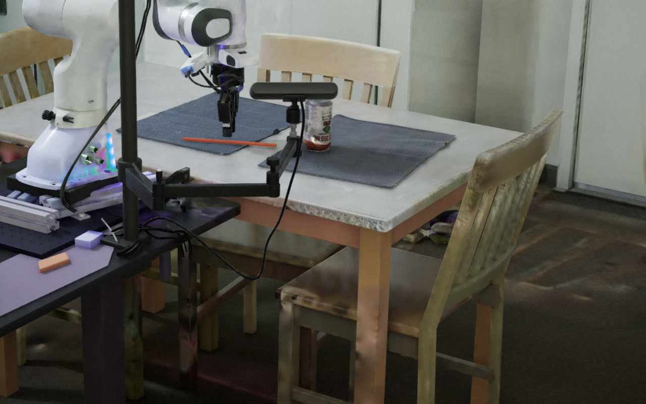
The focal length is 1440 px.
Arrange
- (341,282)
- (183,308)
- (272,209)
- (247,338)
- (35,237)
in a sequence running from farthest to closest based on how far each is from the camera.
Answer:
(247,338) → (183,308) → (341,282) → (272,209) → (35,237)

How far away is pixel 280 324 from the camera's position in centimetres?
339.8

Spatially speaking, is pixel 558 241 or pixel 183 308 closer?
pixel 183 308

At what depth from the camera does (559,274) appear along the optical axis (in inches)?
184.23

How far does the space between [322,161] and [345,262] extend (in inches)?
13.14

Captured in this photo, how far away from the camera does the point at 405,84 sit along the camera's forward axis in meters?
5.11

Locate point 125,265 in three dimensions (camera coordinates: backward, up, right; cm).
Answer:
(-277.7, -12.3, -38.1)

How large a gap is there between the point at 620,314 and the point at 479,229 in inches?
55.83

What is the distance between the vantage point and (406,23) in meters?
5.04

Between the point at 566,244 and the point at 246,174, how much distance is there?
1993 millimetres

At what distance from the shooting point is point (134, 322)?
12.175ft

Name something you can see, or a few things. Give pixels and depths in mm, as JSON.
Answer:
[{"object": "bracket", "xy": [173, 203], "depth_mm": 3058}, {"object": "flat sheet", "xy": [21, 277], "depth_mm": 2696}, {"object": "dark grey placemat", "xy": [370, 153], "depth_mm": 3386}, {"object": "chair", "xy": [374, 69], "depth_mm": 3869}]

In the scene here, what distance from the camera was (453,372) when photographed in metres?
4.00

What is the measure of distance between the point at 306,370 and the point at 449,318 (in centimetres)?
78.7

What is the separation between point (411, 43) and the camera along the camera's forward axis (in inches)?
199.30

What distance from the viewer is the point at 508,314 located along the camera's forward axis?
4.37m

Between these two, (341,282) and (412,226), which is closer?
(412,226)

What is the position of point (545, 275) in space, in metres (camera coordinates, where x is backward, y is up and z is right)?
(-4.668, -0.240, 0.723)
